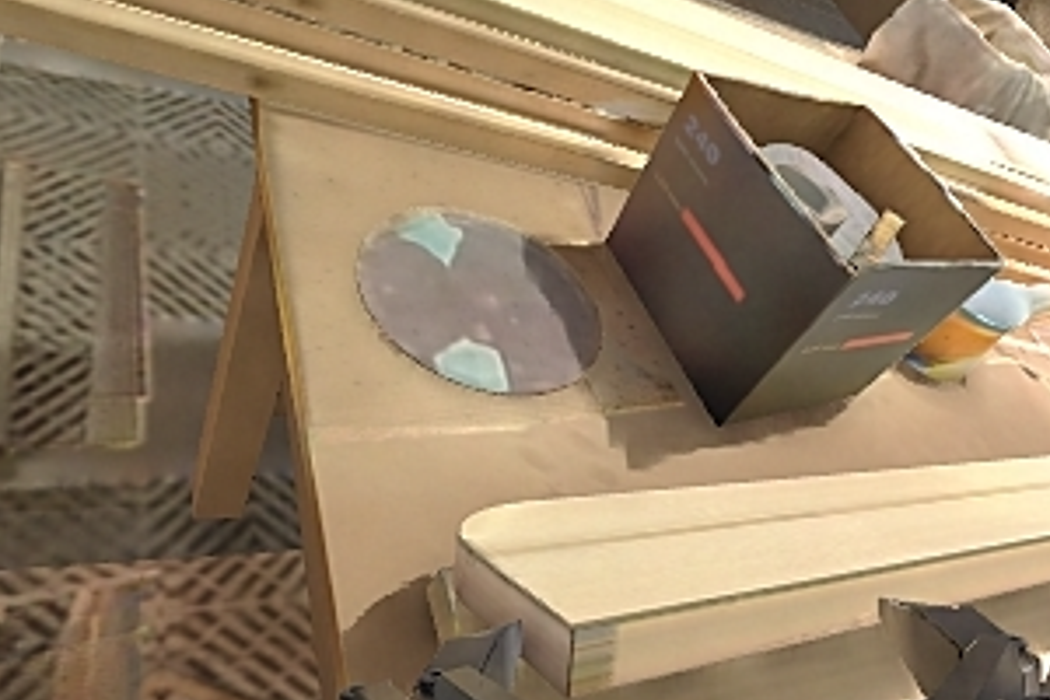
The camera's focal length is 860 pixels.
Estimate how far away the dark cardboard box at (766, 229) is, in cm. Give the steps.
Real span ≈ 18.0 cm
Endpoints: (668, 115), (887, 370)
Apparent span = √((887 − 668)² + (370 − 115)²) = 336 px
Distance from the camera = focal length × real span / apparent span = 860 × 18.0 / 336 = 46.1 cm
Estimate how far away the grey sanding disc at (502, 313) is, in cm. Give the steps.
Real span ≈ 12.2 cm
Endpoints: (360, 242), (596, 360)
Apparent span = √((596 − 360)² + (360 − 242)²) = 264 px
Distance from the camera = focal length × real span / apparent span = 860 × 12.2 / 264 = 39.7 cm
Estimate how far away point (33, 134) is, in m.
1.304
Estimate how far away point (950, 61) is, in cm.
78.3
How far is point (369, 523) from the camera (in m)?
0.308
